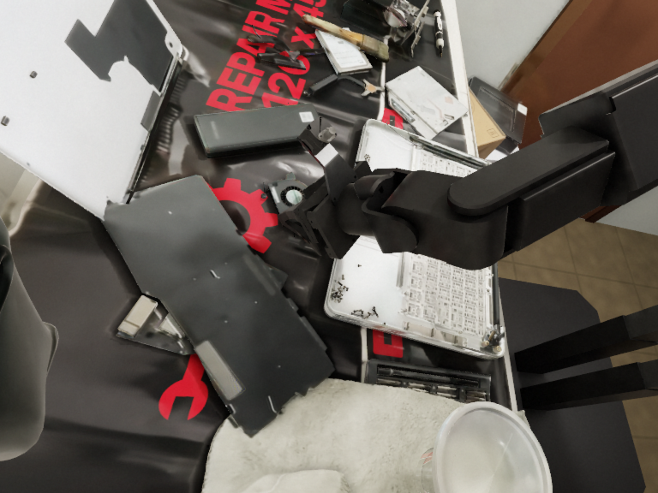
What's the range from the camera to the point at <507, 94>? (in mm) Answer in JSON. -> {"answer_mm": 1166}
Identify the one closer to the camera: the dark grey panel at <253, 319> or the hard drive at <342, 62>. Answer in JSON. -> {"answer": "dark grey panel"}
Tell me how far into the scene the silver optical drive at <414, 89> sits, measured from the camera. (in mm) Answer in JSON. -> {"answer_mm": 678}
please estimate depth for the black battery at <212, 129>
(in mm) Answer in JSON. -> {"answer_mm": 527}
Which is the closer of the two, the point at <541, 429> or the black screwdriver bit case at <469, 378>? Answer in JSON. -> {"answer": "black screwdriver bit case at <469, 378>"}
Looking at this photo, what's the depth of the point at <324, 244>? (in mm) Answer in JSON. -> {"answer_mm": 447}
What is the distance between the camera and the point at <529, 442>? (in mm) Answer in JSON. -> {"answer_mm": 354}
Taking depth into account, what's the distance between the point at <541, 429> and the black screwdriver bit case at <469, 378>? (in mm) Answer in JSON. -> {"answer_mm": 716}
